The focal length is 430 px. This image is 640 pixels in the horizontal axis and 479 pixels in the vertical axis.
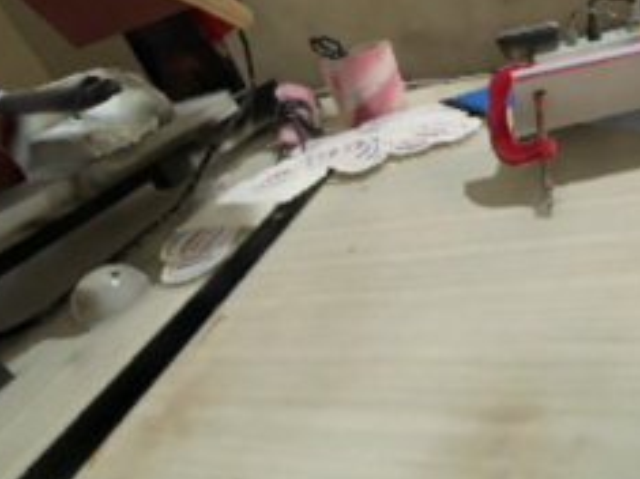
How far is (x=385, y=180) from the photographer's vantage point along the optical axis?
18.35 inches

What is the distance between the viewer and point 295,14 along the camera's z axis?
90.4 cm

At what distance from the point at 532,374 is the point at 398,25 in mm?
809

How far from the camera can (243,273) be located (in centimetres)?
42.8

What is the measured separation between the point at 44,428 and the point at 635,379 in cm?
36.9

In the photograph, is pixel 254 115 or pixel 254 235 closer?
pixel 254 235

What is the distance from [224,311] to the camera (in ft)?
1.27

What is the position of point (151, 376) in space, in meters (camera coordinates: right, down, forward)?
(-0.103, 0.091, 0.359)

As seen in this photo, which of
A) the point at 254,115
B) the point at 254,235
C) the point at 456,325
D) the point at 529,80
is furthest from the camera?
the point at 254,115

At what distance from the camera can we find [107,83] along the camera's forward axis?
33.8 cm

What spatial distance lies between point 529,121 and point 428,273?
0.613 feet

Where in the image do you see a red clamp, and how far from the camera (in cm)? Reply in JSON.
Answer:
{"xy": [497, 118], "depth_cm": 32.2}

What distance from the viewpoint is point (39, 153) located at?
49.0cm

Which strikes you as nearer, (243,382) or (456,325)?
(456,325)

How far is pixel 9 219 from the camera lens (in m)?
0.40

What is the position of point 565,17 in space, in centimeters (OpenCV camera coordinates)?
(47.5, -43.1, 67.8)

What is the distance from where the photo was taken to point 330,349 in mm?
292

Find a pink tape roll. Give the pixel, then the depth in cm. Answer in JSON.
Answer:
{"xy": [379, 63], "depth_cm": 61.5}

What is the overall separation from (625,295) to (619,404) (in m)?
0.07
